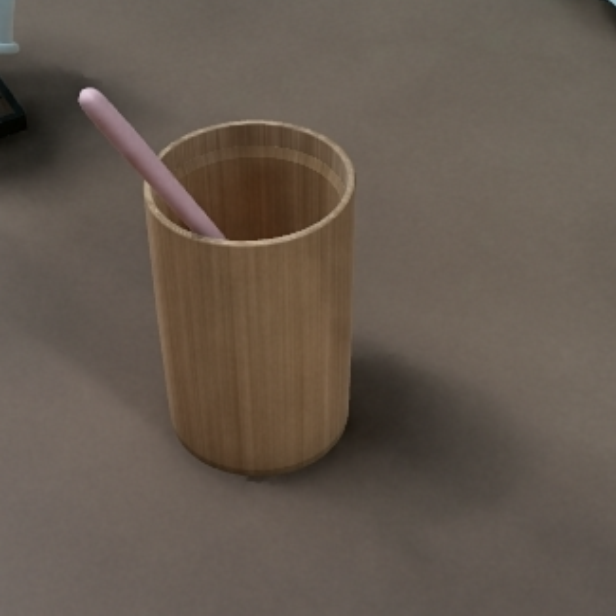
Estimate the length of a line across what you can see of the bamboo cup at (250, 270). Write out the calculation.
True size ≈ 14.6 cm
Edges: (250, 121), (250, 475)
Apparent size = 475 − 121 = 354 px
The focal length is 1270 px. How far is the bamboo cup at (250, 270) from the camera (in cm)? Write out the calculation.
Distance from the camera = focal length × true size ÷ apparent size = 1270 × 14.6 ÷ 354 = 52.4 cm
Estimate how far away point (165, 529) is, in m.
0.515
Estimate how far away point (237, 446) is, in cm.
52.0
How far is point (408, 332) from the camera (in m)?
0.591
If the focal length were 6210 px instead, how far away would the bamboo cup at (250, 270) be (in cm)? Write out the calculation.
Distance from the camera = focal length × true size ÷ apparent size = 6210 × 14.6 ÷ 354 = 256.1 cm
